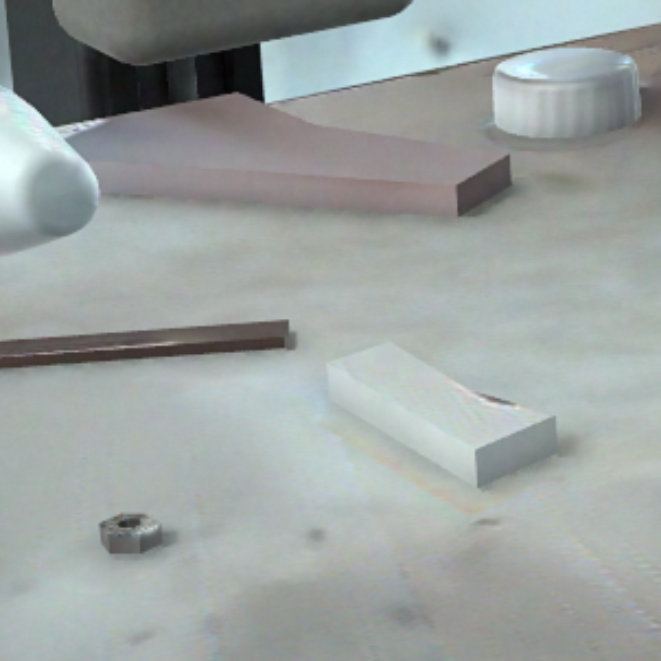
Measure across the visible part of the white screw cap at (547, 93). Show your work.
Physical size ≈ 5.5 cm
Endpoints: (493, 93), (638, 93)
Size in the image = 638 - 493 = 145 px
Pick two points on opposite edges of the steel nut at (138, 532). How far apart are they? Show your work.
Physical size ≈ 1.7 cm
Endpoints: (100, 532), (161, 532)
Size in the image = 161 - 100 = 61 px
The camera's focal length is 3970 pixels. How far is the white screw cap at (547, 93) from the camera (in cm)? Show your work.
Distance = focal length × physical size / size in the image = 3970 × 5.5 / 145 = 150.6 cm
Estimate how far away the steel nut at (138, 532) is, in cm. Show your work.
Distance = focal length × physical size / size in the image = 3970 × 1.7 / 61 = 110.6 cm
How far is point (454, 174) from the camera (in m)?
1.42
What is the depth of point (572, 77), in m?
1.50
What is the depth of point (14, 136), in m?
0.74
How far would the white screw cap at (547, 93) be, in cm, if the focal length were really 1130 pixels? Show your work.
Distance = focal length × physical size / size in the image = 1130 × 5.5 / 145 = 42.9 cm
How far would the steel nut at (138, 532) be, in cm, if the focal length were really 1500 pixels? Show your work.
Distance = focal length × physical size / size in the image = 1500 × 1.7 / 61 = 41.8 cm
